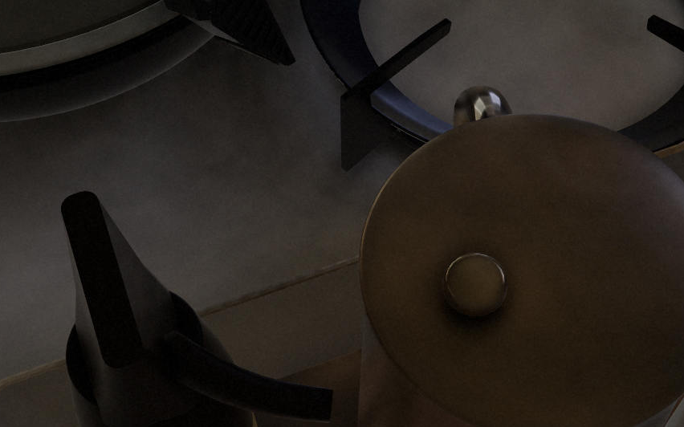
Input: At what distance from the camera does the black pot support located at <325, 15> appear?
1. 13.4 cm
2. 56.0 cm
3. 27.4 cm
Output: 2
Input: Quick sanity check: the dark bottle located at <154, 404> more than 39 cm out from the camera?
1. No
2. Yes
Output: 1
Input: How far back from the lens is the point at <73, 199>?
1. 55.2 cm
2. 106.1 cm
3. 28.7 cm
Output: 3
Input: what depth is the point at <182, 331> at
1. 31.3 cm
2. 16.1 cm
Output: 1
